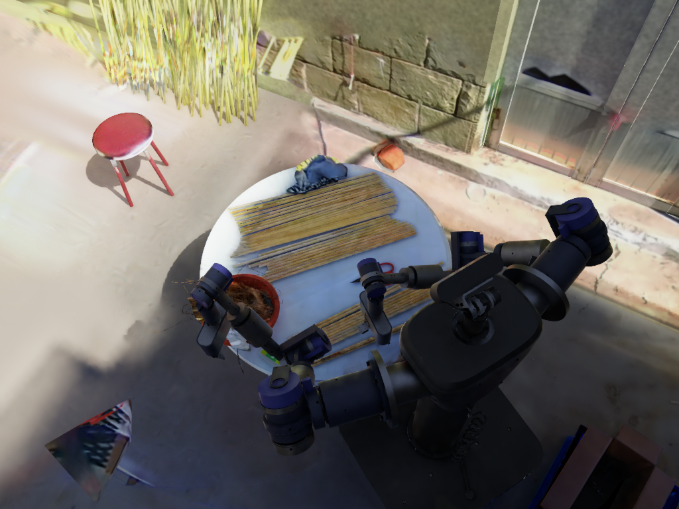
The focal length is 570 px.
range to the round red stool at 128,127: 2.84 m
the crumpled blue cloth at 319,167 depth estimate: 2.20 m
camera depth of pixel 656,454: 2.01 m
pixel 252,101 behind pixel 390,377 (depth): 2.05 m
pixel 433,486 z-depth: 1.91 m
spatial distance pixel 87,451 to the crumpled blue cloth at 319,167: 1.41 m
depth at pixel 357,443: 2.00 m
